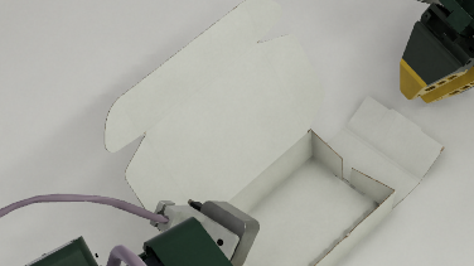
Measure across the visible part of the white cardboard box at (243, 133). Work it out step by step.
Actual span: about 23.3 cm
Opposite edges: (162, 64), (364, 237)
Span in the image = sqrt((364 - 162)^2 + (237 - 64)^2) = 266 px
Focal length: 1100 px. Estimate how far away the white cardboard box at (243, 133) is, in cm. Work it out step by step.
Distance = focal length * actual span / span in the image = 1100 * 23.3 / 266 = 96.4 cm
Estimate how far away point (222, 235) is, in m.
0.810
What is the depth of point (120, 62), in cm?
113.0
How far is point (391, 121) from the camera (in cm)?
105.6
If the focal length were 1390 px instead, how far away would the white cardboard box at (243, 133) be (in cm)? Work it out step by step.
Distance = focal length * actual span / span in the image = 1390 * 23.3 / 266 = 121.8 cm
